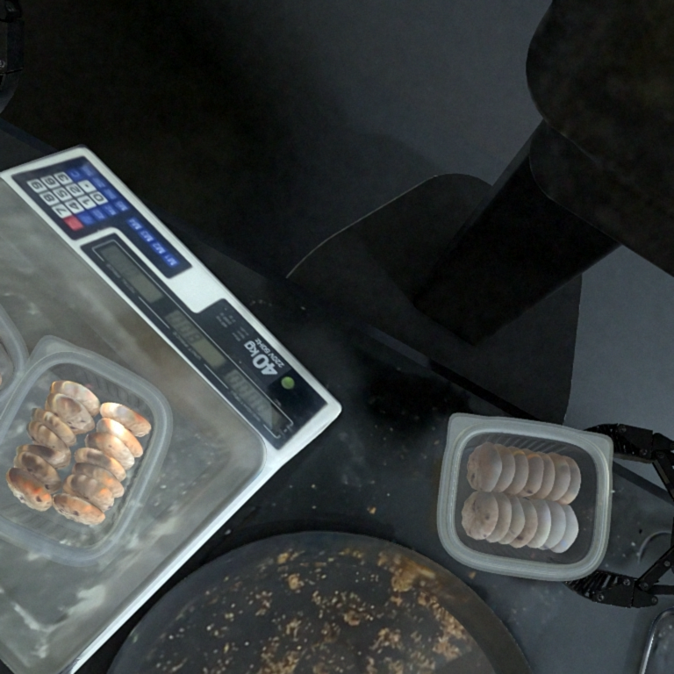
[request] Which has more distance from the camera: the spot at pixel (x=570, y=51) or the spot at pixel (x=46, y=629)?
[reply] spot at pixel (x=46, y=629)
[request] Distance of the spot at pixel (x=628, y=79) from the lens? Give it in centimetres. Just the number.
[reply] 40.9
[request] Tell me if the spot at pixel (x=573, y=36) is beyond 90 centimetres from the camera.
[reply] No
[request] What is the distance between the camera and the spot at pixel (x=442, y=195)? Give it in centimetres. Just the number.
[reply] 157.9
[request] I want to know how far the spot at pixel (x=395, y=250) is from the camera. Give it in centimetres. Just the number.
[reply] 154.7
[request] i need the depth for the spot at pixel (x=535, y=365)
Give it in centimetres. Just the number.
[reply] 153.1
